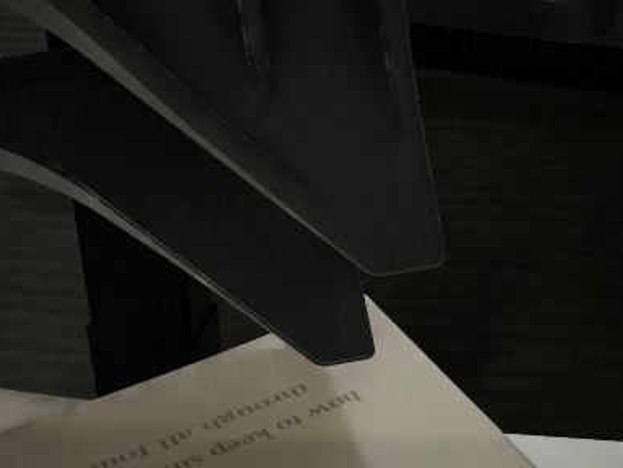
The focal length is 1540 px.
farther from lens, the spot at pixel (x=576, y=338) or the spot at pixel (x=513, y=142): the spot at pixel (x=513, y=142)
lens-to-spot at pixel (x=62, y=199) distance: 1.8 meters
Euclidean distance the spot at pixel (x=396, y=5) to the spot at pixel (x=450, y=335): 1.4 meters
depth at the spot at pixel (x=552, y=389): 1.5 meters
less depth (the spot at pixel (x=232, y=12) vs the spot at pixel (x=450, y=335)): the spot at pixel (x=232, y=12)
